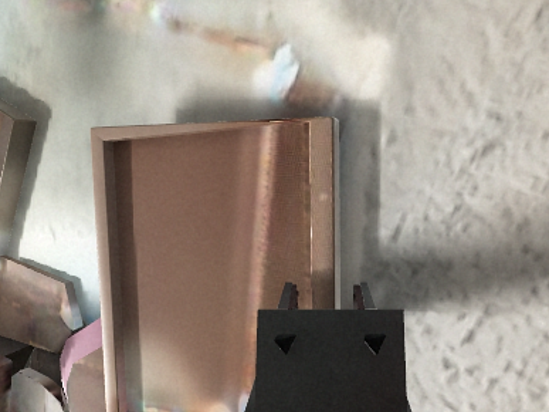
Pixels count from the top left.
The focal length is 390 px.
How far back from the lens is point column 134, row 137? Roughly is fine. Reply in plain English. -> The range from the camera to point column 134, row 137 is 21 centimetres.
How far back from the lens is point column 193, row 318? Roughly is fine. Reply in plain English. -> The range from the camera to point column 193, row 318 is 22 centimetres.
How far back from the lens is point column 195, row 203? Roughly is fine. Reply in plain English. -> The range from the camera to point column 195, row 203 is 21 centimetres.
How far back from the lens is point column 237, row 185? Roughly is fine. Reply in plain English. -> The range from the camera to point column 237, row 185 is 20 centimetres.
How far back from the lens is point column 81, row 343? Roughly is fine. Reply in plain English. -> The range from the camera to point column 81, row 343 is 27 centimetres.
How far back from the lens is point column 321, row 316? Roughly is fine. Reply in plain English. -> The range from the camera to point column 321, row 316 is 7 centimetres.
